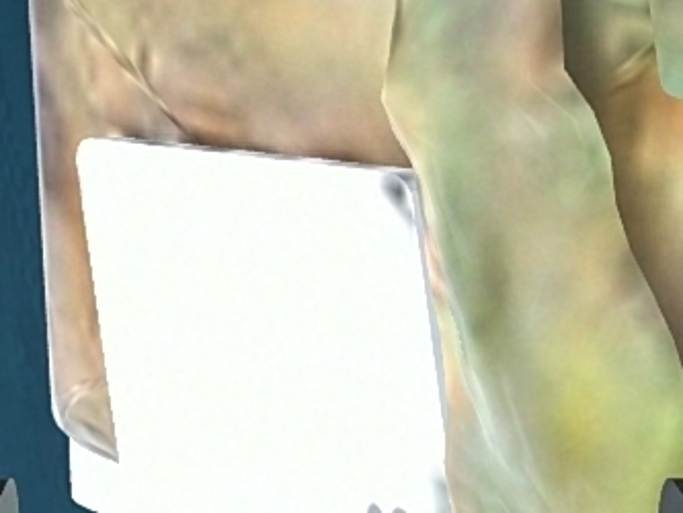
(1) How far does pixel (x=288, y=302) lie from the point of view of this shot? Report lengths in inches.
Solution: 9.6
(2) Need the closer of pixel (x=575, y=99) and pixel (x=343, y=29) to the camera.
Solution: pixel (x=575, y=99)
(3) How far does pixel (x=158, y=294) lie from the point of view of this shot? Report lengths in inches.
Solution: 10.6
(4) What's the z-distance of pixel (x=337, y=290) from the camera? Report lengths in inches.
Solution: 9.3
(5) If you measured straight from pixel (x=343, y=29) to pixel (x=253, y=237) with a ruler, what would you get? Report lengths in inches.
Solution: 1.3
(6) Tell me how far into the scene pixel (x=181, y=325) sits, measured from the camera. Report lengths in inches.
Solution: 10.4
